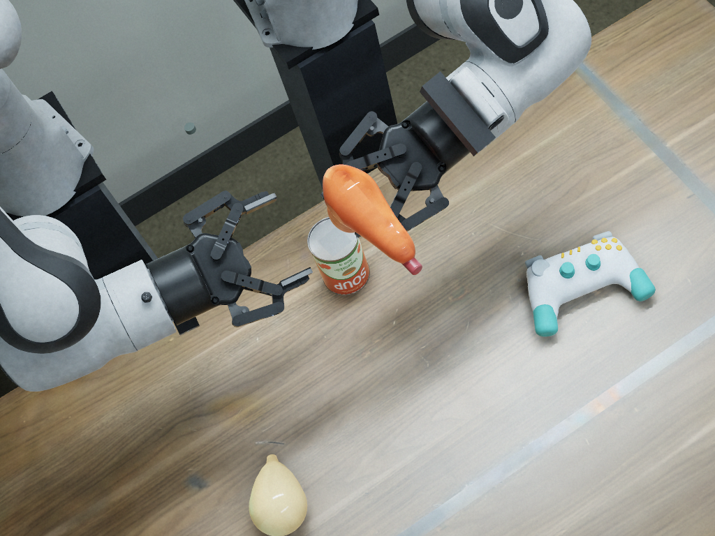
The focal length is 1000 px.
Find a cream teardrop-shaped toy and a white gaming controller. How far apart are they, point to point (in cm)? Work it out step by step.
Cream teardrop-shaped toy: at (274, 488), depth ≈ 117.3 cm
White gaming controller: at (551, 276), depth ≈ 126.5 cm
Gap across the image ≈ 42.5 cm
Depth gap = 126.5 − 117.3 = 9.2 cm
Distance = √(gap across the image² + depth gap²) = √(42.5² + 9.2²) = 43.5 cm
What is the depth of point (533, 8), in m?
1.04
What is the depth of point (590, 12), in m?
2.61
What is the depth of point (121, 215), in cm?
162.2
